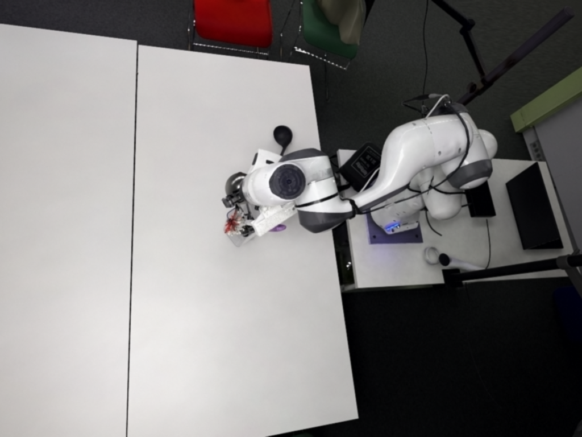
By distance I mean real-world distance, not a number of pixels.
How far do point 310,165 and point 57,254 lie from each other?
0.94 m

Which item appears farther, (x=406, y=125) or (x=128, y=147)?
(x=128, y=147)

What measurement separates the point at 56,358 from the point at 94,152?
2.273ft

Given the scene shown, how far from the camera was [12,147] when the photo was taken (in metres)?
1.22

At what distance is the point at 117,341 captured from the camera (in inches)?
44.49

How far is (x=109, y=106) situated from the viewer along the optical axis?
4.461ft

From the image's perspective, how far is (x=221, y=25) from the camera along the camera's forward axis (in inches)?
77.79

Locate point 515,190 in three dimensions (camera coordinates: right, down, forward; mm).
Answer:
(1071, -131, 1702)

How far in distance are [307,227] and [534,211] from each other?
132.0 centimetres

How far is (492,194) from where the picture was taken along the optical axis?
1.74 meters

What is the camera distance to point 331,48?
2136 millimetres

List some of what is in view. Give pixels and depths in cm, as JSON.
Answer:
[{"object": "black ladle", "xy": [279, 132], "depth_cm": 151.4}, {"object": "open laptop", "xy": [533, 196], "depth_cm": 157.7}, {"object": "red chair", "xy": [213, 15], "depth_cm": 198.1}]

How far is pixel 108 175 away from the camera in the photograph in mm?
1280

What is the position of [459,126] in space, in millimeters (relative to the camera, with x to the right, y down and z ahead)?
(356, -194, 755)

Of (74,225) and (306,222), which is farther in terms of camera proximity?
(74,225)

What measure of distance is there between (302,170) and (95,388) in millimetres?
940

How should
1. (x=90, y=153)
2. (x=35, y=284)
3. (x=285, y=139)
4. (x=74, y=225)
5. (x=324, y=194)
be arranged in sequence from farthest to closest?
1. (x=285, y=139)
2. (x=90, y=153)
3. (x=74, y=225)
4. (x=35, y=284)
5. (x=324, y=194)

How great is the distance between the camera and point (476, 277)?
1.38 m
